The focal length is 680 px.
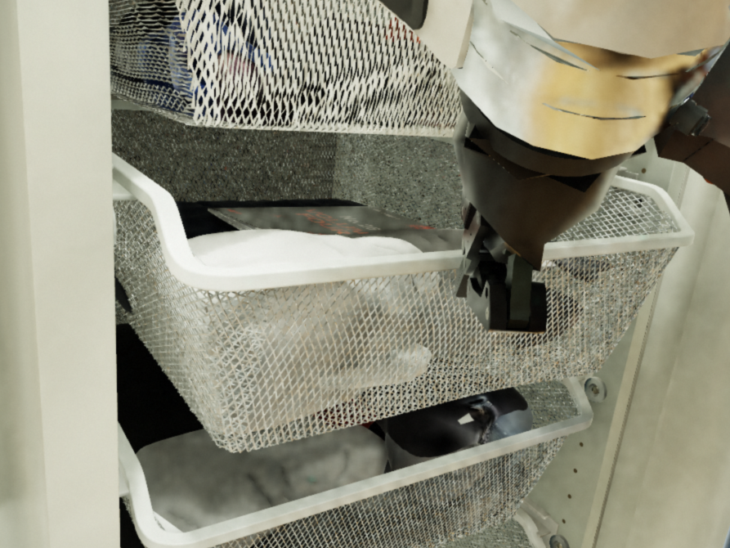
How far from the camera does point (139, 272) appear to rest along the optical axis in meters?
0.488

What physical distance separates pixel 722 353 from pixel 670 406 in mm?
76

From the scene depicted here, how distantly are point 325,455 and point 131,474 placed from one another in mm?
190

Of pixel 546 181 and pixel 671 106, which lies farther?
pixel 546 181

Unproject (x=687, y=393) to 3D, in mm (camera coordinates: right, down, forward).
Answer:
(297, 110, 619)

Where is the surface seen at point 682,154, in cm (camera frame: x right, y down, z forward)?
(11.6, -4.4, 24.7)

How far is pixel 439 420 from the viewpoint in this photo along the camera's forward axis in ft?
2.063

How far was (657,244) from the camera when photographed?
516 millimetres

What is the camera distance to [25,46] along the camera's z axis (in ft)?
1.018

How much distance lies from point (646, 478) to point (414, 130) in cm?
42.9

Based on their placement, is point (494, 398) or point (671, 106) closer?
point (671, 106)

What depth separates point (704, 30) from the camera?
0.187 metres

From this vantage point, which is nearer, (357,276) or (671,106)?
(671,106)

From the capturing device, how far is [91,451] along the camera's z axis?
1.272 ft

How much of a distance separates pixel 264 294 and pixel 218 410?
0.322 ft

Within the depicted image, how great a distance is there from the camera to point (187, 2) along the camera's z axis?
1.196 feet

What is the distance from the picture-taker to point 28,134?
322 millimetres

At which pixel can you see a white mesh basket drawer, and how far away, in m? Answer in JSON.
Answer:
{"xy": [521, 520], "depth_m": 0.750}
